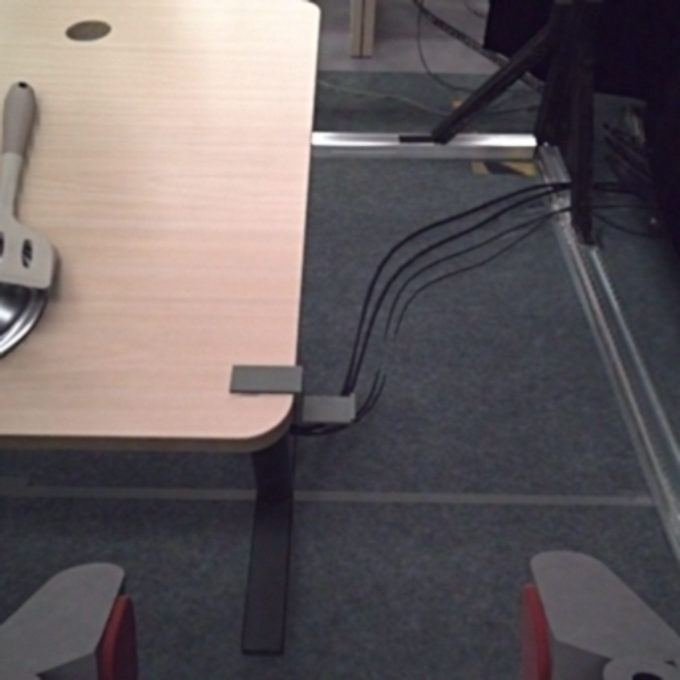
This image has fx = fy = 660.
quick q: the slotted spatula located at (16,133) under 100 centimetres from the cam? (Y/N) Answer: Y.
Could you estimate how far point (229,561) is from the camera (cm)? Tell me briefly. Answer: From the lens, point (229,561) is about 103.6 centimetres away.
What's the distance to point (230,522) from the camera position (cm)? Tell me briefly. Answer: From the lens, point (230,522) is about 107.7 centimetres away.
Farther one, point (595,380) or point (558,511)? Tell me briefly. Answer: Between point (595,380) and point (558,511), the greater distance from the camera belongs to point (595,380).
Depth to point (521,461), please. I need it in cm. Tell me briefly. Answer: Measured from the camera, point (521,461) is 115.6 centimetres away.
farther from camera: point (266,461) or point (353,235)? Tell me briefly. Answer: Of point (266,461) and point (353,235), the one sitting further away is point (353,235).
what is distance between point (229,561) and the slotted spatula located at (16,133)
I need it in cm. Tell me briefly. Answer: The distance separating point (229,561) and the slotted spatula located at (16,133) is roughly 70.6 centimetres.
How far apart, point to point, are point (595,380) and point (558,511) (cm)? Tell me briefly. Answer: In the real scene, point (595,380) and point (558,511) are separated by 29.9 centimetres, point to point.
